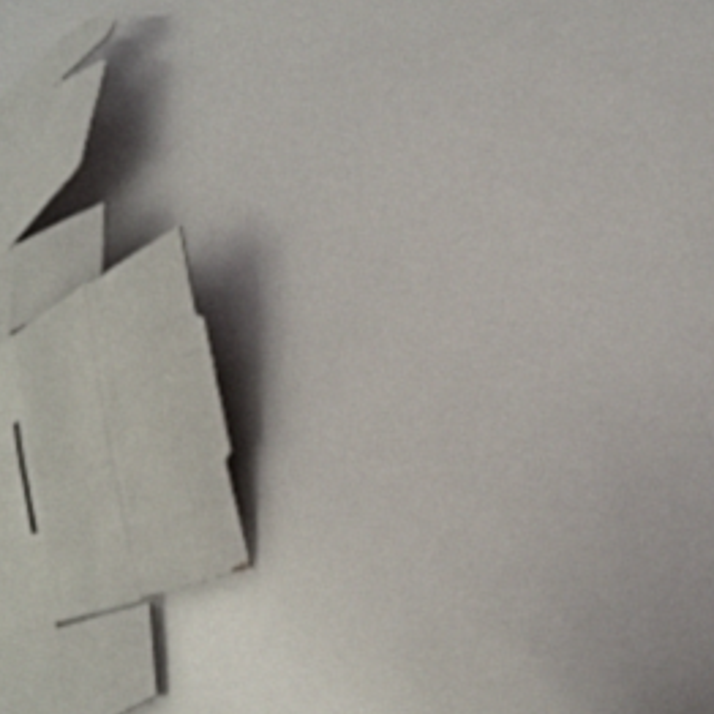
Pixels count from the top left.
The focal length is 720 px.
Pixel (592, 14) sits 176 mm from the camera.
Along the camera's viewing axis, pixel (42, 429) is 217 mm out.
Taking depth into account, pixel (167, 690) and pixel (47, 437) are 90 mm apart.
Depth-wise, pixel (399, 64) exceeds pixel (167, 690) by 34 mm.
